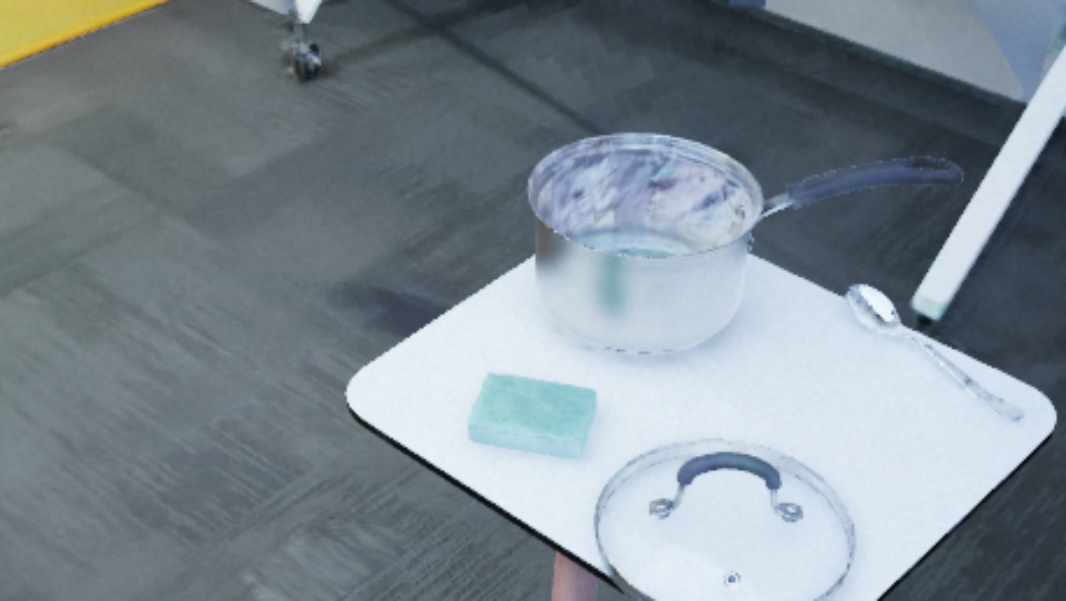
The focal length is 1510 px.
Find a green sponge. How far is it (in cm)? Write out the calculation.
Location: (534, 418)
Endpoints: (474, 404), (590, 425)
Size in pixels = √((590 - 474)² + (425 - 404)²) = 118 px
Physical size ≈ 8.2 cm
Depth = focal length × physical size / size in pixels = 1510 × 8.2 / 118 = 104.9 cm
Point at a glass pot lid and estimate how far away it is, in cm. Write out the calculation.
Location: (678, 557)
Endpoints: (595, 535), (855, 535)
Size in pixels = 855 - 595 = 260 px
Physical size ≈ 16.6 cm
Depth = focal length × physical size / size in pixels = 1510 × 16.6 / 260 = 96.4 cm
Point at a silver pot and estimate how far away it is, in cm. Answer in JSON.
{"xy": [652, 273], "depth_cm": 107.2}
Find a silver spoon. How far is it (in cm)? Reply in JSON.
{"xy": [873, 310], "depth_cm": 117.8}
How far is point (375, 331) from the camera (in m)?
2.163
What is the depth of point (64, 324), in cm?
214.9
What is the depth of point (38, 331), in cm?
213.5
